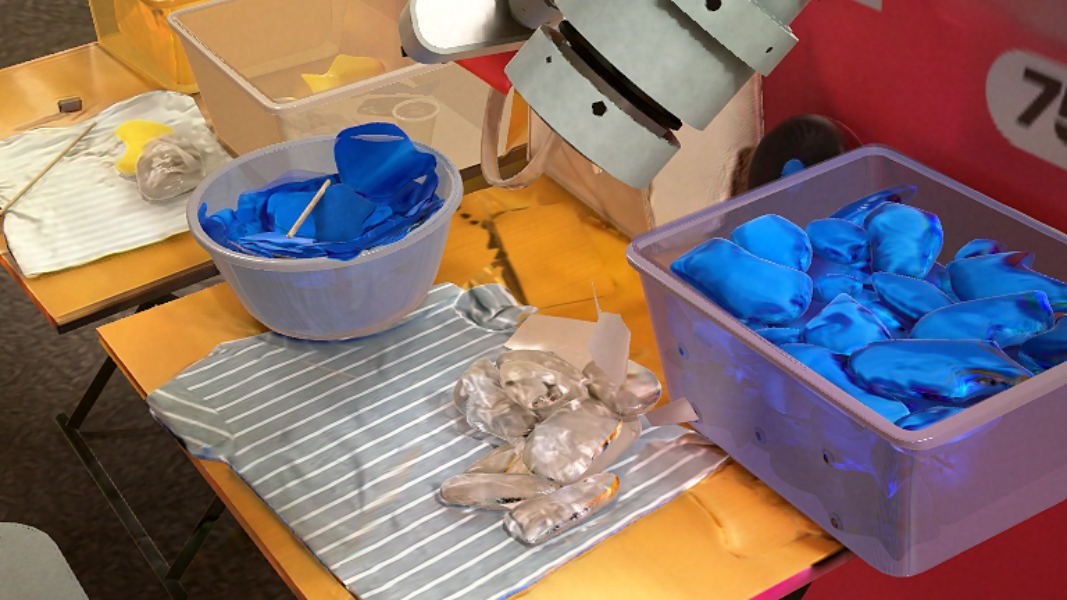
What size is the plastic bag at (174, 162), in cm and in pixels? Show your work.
Physical size ≈ 6.9 cm
Edges: (136, 171), (201, 157)
Size in the image = sqrt((201 - 136)^2 + (171 - 157)^2) = 66 px
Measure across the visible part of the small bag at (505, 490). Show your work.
Physical size ≈ 8.4 cm
Edges: (439, 490), (554, 490)
Size in the image = 554 - 439 = 115 px
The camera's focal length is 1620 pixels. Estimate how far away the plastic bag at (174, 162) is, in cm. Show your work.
Distance = focal length * physical size / size in the image = 1620 * 6.9 / 66 = 169.4 cm
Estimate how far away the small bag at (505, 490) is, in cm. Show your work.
Distance = focal length * physical size / size in the image = 1620 * 8.4 / 115 = 118.3 cm
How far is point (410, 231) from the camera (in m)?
1.314
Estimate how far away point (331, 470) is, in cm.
122.6
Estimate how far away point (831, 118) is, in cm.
138.3
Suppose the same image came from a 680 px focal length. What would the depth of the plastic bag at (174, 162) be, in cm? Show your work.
Distance = focal length * physical size / size in the image = 680 * 6.9 / 66 = 71.1 cm
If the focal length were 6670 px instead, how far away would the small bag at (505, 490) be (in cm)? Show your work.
Distance = focal length * physical size / size in the image = 6670 * 8.4 / 115 = 487.2 cm
